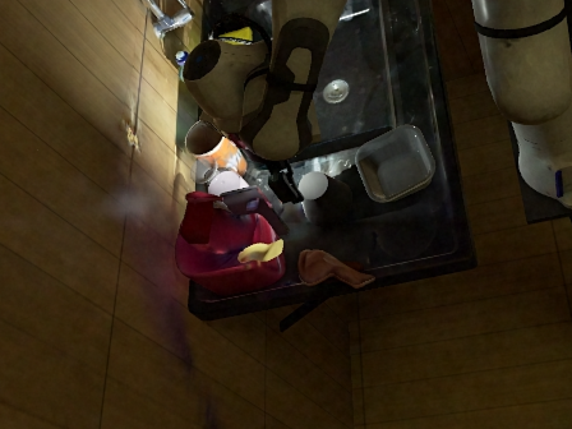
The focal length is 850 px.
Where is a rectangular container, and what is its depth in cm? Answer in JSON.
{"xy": [405, 151], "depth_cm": 154.0}
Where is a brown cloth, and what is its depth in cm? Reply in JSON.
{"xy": [324, 266], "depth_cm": 141.3}
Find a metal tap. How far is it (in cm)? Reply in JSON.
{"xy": [181, 18], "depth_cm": 165.9}
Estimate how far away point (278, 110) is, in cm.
110.1
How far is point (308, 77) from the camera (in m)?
1.062
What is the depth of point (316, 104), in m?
1.839
